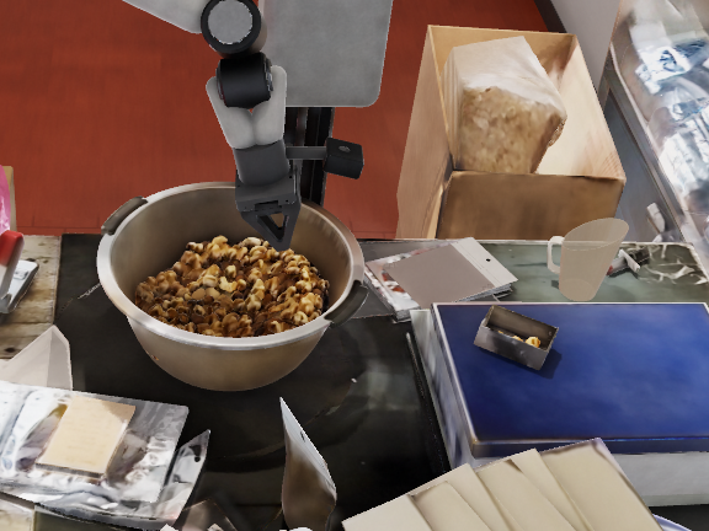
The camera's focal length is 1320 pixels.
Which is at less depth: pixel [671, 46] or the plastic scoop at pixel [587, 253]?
plastic scoop at pixel [587, 253]
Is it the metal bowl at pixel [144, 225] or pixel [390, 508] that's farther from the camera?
metal bowl at pixel [144, 225]
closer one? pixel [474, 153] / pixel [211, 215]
pixel [211, 215]
